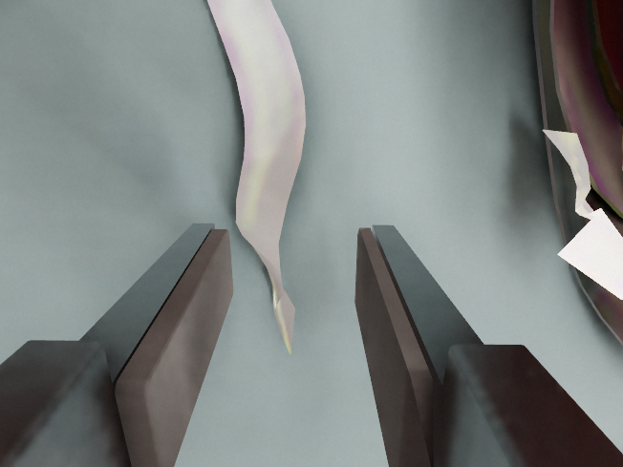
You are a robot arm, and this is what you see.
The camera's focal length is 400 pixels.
Measured from the camera, the wavy white strip at (264,173) is 8.7 centimetres away.
Weighing the short white strip at (619,268) against the spot at (185,349) for camera distance, the nearer is the spot at (185,349).
The 3D distance between the spot at (281,224) and the wavy white strip at (264,173) comes to 1.3 centimetres.
Taking depth into account, the spot at (298,95) and the short white strip at (619,268) are 8.5 centimetres apart.
How much farther the spot at (281,224) is than the spot at (196,240) from the camera: 2.5 centimetres.
